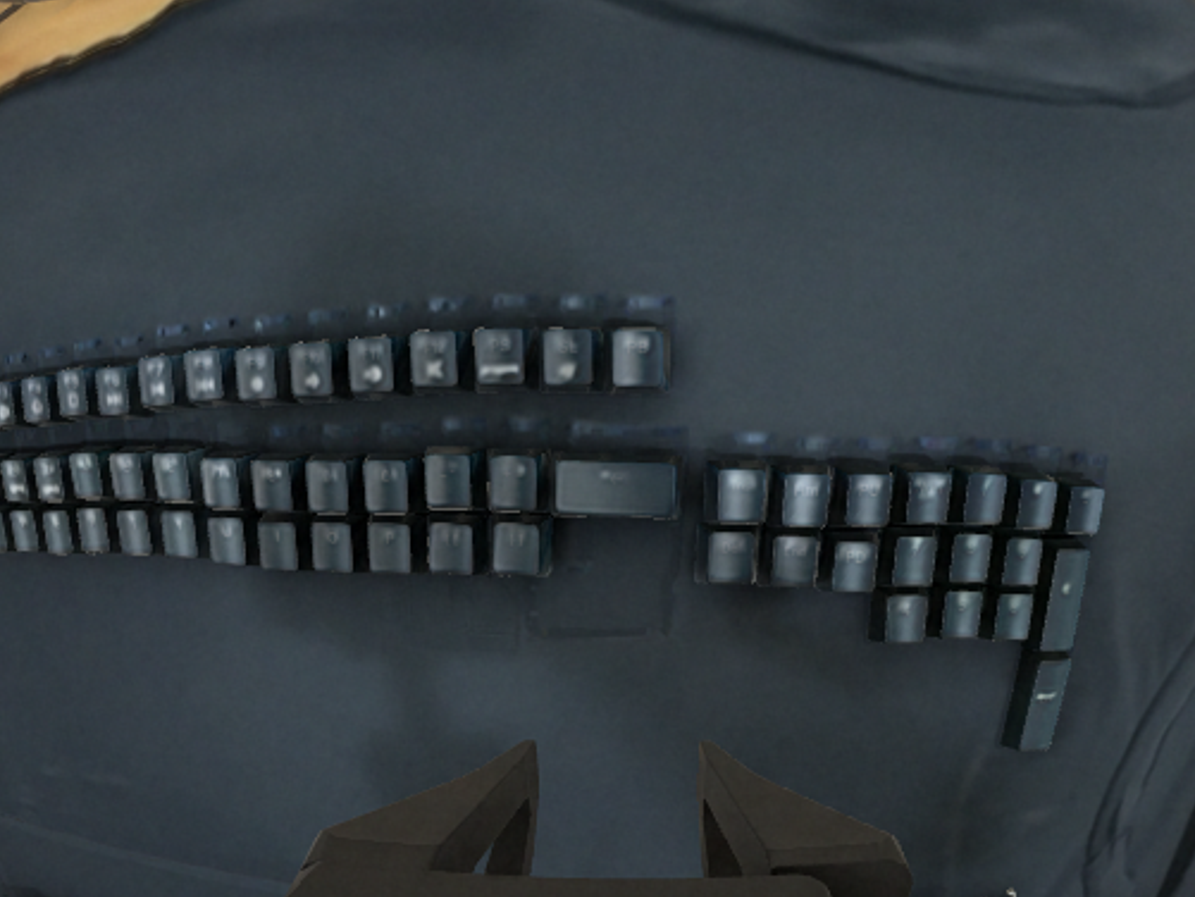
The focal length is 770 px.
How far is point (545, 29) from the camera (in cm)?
18.0
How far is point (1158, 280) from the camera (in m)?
0.20
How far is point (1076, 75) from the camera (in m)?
0.17
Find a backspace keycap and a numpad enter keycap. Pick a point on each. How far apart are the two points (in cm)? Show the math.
Backspace keycap: at (647, 483), depth ≈ 20.4 cm
Numpad enter keycap: at (1048, 683), depth ≈ 22.4 cm
Offset in the image plane ≈ 14.5 cm
Depth offset = 22.4 - 20.4 = 2.0 cm
Total distance = sqrt(offset in the image plane^2 + depth offset^2) = sqrt(14.5^2 + 2.0^2) = 14.6 cm
